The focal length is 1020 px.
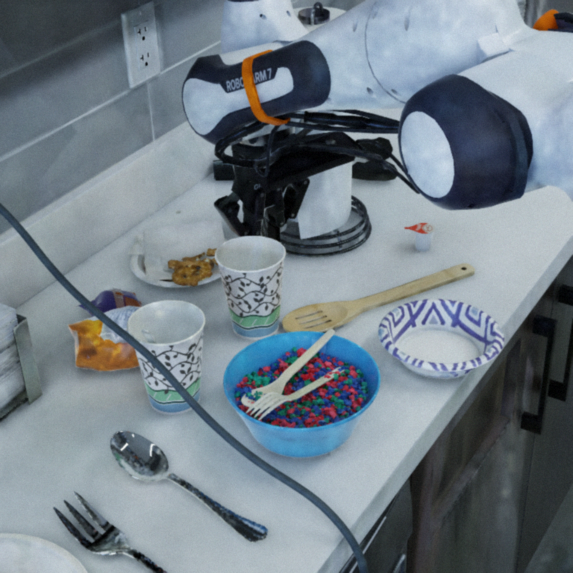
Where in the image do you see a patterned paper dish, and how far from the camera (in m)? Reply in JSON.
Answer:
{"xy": [424, 330], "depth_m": 1.316}

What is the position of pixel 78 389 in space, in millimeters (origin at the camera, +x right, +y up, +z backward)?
(-252, -125, -1242)

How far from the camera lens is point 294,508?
1.066 metres

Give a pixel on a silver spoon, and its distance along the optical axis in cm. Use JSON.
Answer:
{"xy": [139, 465], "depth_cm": 112.0}

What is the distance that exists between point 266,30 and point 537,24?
1.252 ft

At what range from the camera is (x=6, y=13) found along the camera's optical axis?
1.262 metres

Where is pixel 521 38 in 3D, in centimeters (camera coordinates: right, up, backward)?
(18.9, 19.9, -81.9)

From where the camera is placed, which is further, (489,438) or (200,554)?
(489,438)

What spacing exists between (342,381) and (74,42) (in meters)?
0.599

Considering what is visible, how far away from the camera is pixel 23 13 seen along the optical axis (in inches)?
50.63

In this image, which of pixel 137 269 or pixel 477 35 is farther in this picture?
pixel 137 269

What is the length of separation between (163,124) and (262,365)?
54.7cm

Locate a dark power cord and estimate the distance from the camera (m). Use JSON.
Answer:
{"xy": [214, 424], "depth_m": 1.057}

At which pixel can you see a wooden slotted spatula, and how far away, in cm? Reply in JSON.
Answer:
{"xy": [300, 316], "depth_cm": 134.3}

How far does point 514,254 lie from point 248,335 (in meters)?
0.424

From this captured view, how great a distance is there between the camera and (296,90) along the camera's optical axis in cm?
95.0

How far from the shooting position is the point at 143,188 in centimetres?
156.6

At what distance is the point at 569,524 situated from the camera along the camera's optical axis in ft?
7.179

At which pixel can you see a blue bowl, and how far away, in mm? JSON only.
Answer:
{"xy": [257, 356], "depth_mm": 1201}

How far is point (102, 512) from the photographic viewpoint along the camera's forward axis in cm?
106.9

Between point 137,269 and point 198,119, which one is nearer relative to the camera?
point 198,119

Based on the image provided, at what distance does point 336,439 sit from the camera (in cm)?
111.1
